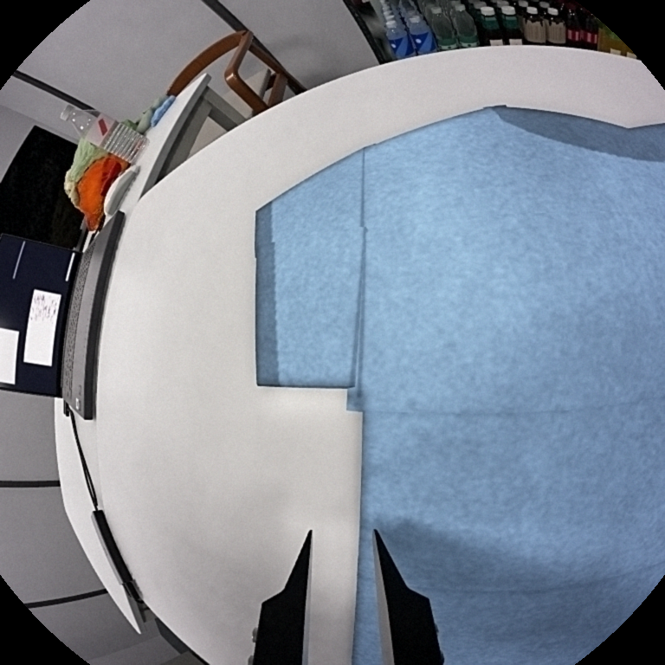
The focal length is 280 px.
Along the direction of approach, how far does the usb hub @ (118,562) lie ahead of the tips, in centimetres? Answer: ~5.0 centimetres
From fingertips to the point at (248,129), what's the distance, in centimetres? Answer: ~29.6 centimetres
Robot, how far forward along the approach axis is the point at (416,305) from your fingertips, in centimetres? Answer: ~4.4 centimetres
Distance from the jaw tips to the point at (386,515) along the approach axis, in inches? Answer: ~0.4 inches
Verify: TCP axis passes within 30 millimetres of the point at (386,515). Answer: yes
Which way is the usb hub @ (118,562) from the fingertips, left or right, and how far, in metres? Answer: 0.302 metres left
